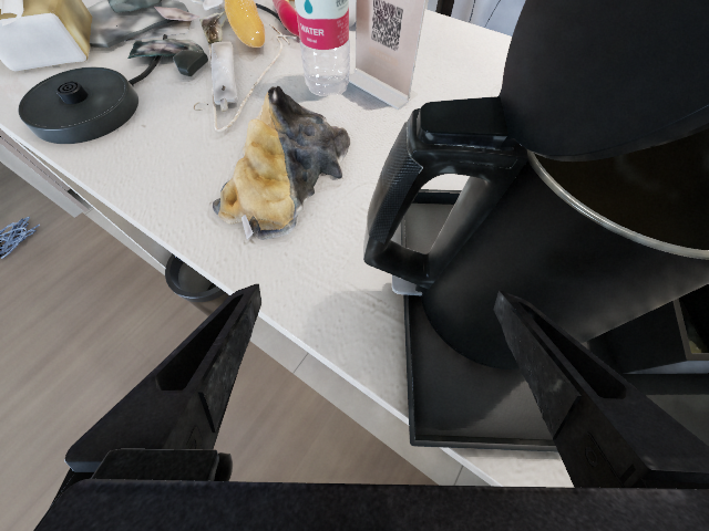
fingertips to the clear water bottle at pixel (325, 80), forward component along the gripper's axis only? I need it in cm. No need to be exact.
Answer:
37 cm.
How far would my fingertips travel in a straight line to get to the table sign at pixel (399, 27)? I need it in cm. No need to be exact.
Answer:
38 cm.
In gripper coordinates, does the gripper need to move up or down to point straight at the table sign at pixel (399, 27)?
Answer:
Up.
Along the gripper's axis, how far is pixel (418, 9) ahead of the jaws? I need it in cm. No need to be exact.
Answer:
33 cm.
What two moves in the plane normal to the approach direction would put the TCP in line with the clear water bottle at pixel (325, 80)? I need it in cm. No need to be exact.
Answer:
Left 5 cm / up 7 cm.
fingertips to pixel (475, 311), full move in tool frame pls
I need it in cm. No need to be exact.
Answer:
Right 7 cm / down 6 cm / forward 6 cm.
